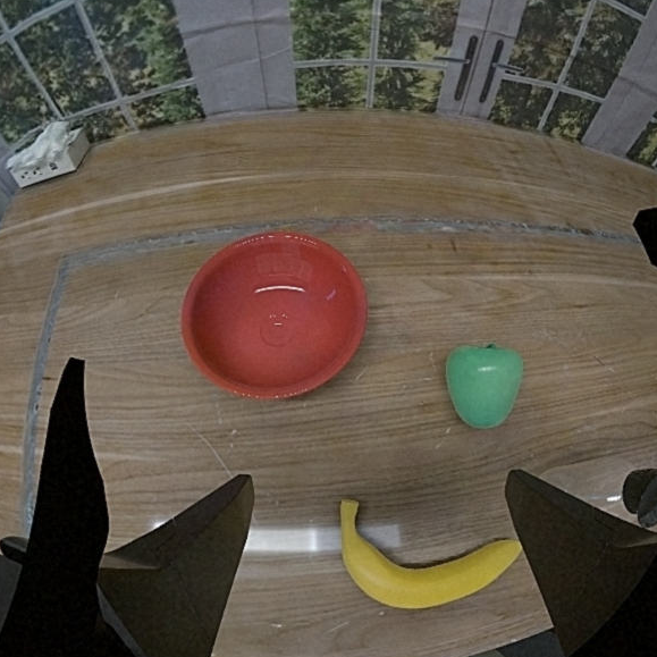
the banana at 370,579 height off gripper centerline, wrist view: 15.9cm down
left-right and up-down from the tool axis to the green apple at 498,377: 10.8cm to the right, 1.8cm down
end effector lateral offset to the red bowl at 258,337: 9.9cm to the left
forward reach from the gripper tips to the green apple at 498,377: 16.3cm
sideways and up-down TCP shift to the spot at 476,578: 9.1cm to the right, 16.8cm down
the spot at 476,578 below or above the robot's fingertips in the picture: below
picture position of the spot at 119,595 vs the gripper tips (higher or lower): lower
